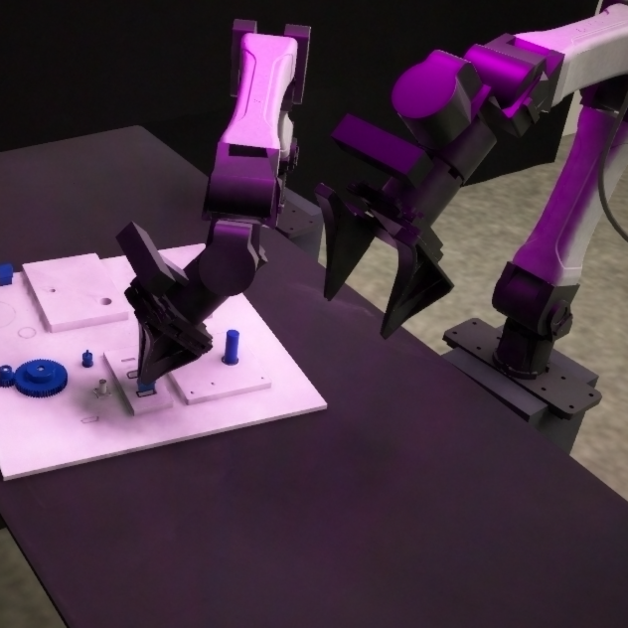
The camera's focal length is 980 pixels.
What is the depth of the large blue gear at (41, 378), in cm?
112.5
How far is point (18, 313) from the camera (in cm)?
127.1
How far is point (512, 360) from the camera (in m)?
1.212
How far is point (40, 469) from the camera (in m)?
1.040
